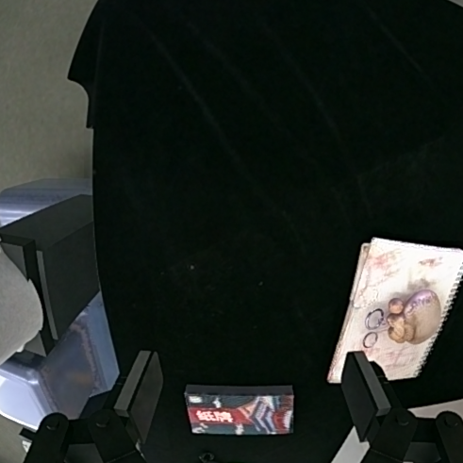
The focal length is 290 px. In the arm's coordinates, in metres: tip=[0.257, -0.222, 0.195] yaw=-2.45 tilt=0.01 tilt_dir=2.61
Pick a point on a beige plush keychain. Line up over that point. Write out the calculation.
Beige plush keychain: pixel (418, 314)
Where the gripper would land: (249, 239)
Error right in the image ≈ 0.185 m
Error up in the image ≈ -0.071 m
Image right, in the arm's axes = (cos(yaw), sin(yaw)) = (cos(-2.45), sin(-2.45)) = (-0.770, -0.638)
Image up, in the arm's axes = (-sin(yaw), cos(yaw)) = (0.638, -0.770)
Move = error right * image right + error up * image up = 0.185 * (-0.770, -0.638) + (-0.071) * (0.638, -0.770) = (-0.188, -0.063) m
Target = tip + move = (0.257, -0.222) + (-0.188, -0.063) = (0.069, -0.285) m
Distance to move = sqrt((-0.188)^2 + (-0.063)^2) = 0.198 m
Lined up before moving (within 0.02 m)? 0.198 >= 0.02, so no
